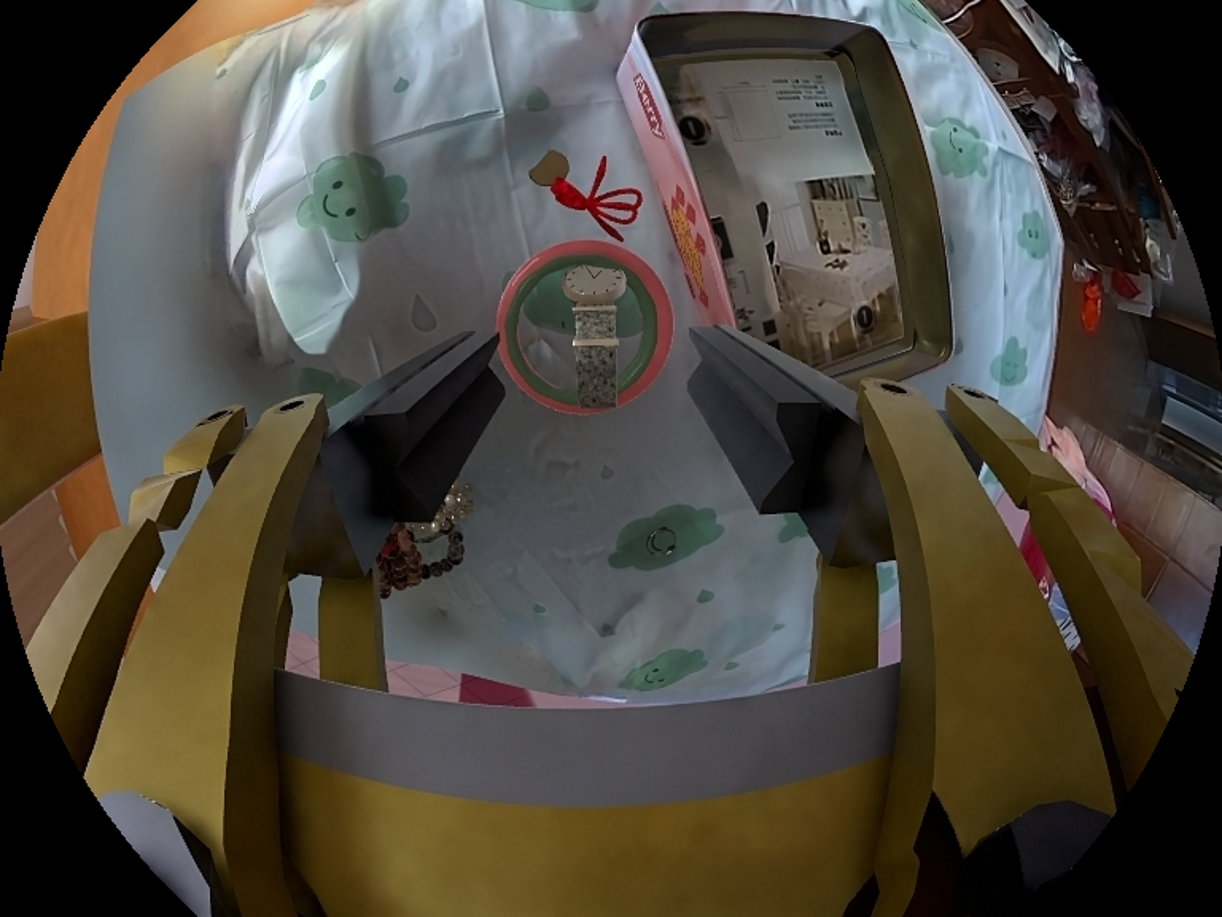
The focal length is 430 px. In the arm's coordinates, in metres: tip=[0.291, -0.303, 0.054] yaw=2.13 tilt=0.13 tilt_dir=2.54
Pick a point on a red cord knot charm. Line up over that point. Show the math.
Red cord knot charm: at (556, 163)
Where the gripper would land: (583, 339)
Gap right in the picture ≈ -0.008 m
Gap up in the picture ≈ 0.084 m
Picture right, in the arm's axes = (cos(yaw), sin(yaw)) = (cos(2.13), sin(2.13)) = (-0.531, 0.848)
Picture up, in the arm's axes = (-sin(yaw), cos(yaw)) = (-0.848, -0.531)
Move = gap right × picture right + gap up × picture up = -0.008 × (-0.531, 0.848) + 0.084 × (-0.848, -0.531) = (-0.067, -0.051) m
Goal = tip + move = (0.291, -0.303) + (-0.067, -0.051) = (0.224, -0.354) m
Distance to move = √((-0.067)² + (-0.051)²) = 0.084 m
Lined up already (within 0.02 m)? 0.084 ≥ 0.02, so no
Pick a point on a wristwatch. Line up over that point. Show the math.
Wristwatch: at (578, 282)
Where the gripper would land: (583, 339)
Gap right in the picture ≈ -0.001 m
Gap up in the picture ≈ 0.023 m
Picture right, in the arm's axes = (cos(yaw), sin(yaw)) = (cos(2.13), sin(2.13)) = (-0.531, 0.848)
Picture up, in the arm's axes = (-sin(yaw), cos(yaw)) = (-0.848, -0.531)
Move = gap right × picture right + gap up × picture up = -0.001 × (-0.531, 0.848) + 0.023 × (-0.848, -0.531) = (-0.019, -0.013) m
Goal = tip + move = (0.291, -0.303) + (-0.019, -0.013) = (0.272, -0.316) m
Distance to move = √((-0.019)² + (-0.013)²) = 0.023 m
Lined up already (within 0.02 m)? 0.023 ≥ 0.02, so no
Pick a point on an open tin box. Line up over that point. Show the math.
Open tin box: at (898, 360)
Where the gripper would land: (583, 339)
Gap right in the picture ≈ 0.189 m
Gap up in the picture ≈ -0.012 m
Picture right, in the arm's axes = (cos(yaw), sin(yaw)) = (cos(2.13), sin(2.13)) = (-0.531, 0.848)
Picture up, in the arm's axes = (-sin(yaw), cos(yaw)) = (-0.848, -0.531)
Move = gap right × picture right + gap up × picture up = 0.189 × (-0.531, 0.848) + (-0.012) × (-0.848, -0.531) = (-0.090, 0.167) m
Goal = tip + move = (0.291, -0.303) + (-0.090, 0.167) = (0.201, -0.136) m
Distance to move = √((-0.090)² + 0.167²) = 0.190 m
Lined up already (within 0.02 m)? 0.190 ≥ 0.02, so no
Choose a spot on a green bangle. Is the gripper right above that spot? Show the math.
Green bangle: at (562, 261)
Where the gripper would land: (583, 339)
Gap right in the picture ≈ -0.007 m
Gap up in the picture ≈ 0.033 m
Picture right, in the arm's axes = (cos(yaw), sin(yaw)) = (cos(2.13), sin(2.13)) = (-0.531, 0.848)
Picture up, in the arm's axes = (-sin(yaw), cos(yaw)) = (-0.848, -0.531)
Move = gap right × picture right + gap up × picture up = -0.007 × (-0.531, 0.848) + 0.033 × (-0.848, -0.531) = (-0.024, -0.023) m
Goal = tip + move = (0.291, -0.303) + (-0.024, -0.023) = (0.267, -0.326) m
Distance to move = √((-0.024)² + (-0.023)²) = 0.033 m
Lined up (within 0.02 m)? 0.033 ≥ 0.02, so no
